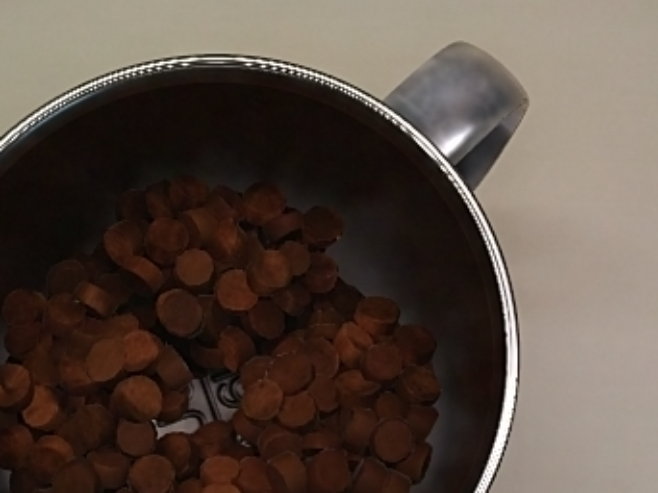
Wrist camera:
Question: Taking 300 mm as the threshold, is the point at <279, 137> beyond it from the camera? True or false?
Answer: False.

Question: Taking 400 mm as the threshold, is the kibble handful at <206, 484> beyond it from the camera? True or false?
Answer: False.

Question: Taking 80 mm as the threshold, is the kibble pellet at <14, 378> beyond it from the camera? True or false?
Answer: True.

Question: Taking 90 mm as the threshold, is the point at <47, 357> beyond it from the camera? True or false?
Answer: True.

Question: Taking 100 mm as the threshold, is the point at <147, 64> beyond it from the camera? True or false?
Answer: True.

Question: Taking 400 mm as the threshold, is the point at <580, 330> beyond it from the camera? True or false?
Answer: False.

Question: What's the range from the camera to the point at <451, 24>? Report lengths in mm. Reply in plain English.
Answer: Its depth is about 258 mm.

Question: Given the point at <262, 120> and the point at <2, 10>, return the one farther from the camera. Reply in plain English.
Answer: Probably the point at <2, 10>.

